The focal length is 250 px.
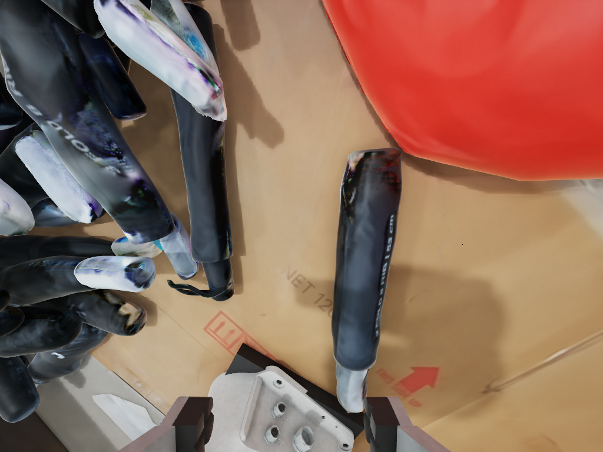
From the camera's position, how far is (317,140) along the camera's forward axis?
10.83 inches

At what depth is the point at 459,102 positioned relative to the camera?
0.14m

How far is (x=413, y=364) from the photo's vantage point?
328mm

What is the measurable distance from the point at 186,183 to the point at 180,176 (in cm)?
5.6

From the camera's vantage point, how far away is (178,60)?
6.38 inches

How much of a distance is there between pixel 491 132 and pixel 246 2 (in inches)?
10.33

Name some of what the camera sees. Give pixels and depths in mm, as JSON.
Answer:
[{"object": "strapped covered umbrella", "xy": [196, 166], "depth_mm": 259}]

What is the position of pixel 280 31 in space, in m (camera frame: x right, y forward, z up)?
(-0.022, 0.253, 0.196)

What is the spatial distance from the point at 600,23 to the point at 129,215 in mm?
324

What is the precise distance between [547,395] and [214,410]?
0.41 metres

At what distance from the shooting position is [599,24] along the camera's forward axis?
88 millimetres

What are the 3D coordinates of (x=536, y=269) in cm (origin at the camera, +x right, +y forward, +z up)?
(25.0, 26.7, -4.7)

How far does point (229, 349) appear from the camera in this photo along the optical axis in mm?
383

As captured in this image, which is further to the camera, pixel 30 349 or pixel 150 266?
pixel 30 349

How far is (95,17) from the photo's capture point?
0.17 m

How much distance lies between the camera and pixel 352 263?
0.851 feet

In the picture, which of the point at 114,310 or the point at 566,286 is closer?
the point at 566,286

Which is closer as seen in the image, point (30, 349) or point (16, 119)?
point (16, 119)
